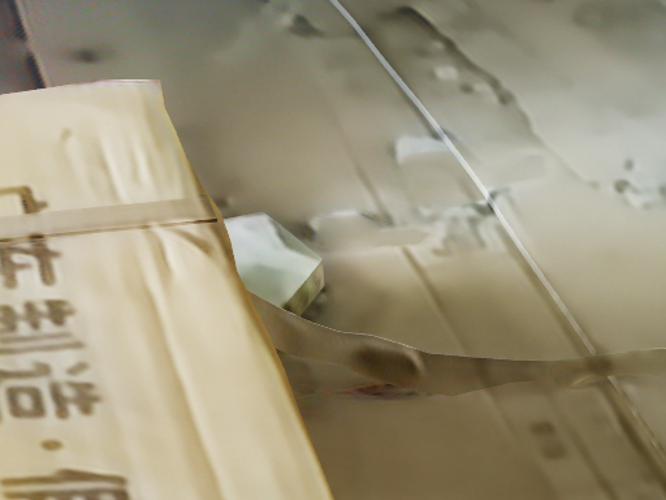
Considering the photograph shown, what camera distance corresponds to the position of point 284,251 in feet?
2.055

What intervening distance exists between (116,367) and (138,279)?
1.23 inches

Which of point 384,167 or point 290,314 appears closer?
point 290,314

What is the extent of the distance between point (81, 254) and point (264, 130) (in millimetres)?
258

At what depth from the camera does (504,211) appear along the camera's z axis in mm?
660

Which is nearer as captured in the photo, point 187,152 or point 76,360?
point 76,360

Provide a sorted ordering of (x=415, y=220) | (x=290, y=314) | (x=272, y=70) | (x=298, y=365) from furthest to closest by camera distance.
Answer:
(x=272, y=70), (x=415, y=220), (x=298, y=365), (x=290, y=314)

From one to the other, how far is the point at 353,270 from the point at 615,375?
0.089m

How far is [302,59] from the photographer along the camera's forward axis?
0.753 metres

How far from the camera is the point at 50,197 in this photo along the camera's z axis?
1.567 ft

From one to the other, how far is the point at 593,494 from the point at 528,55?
23.0 cm

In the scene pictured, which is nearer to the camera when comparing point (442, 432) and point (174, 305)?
point (174, 305)

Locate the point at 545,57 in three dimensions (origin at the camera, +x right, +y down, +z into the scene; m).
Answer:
(0.066, -0.060, 0.744)

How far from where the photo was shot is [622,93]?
0.721 m

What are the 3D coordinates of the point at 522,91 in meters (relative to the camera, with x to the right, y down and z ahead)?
(0.058, -0.048, 0.726)

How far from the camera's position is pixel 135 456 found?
1.294 ft

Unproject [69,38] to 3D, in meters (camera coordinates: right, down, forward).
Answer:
(-0.086, -0.069, 0.774)

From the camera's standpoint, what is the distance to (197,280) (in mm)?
448

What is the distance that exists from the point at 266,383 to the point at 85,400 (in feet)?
0.108

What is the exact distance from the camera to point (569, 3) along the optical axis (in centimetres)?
77.3

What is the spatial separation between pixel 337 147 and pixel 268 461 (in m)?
0.307

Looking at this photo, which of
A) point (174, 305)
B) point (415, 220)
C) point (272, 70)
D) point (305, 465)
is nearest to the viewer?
point (305, 465)

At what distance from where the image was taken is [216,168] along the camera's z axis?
0.689 metres
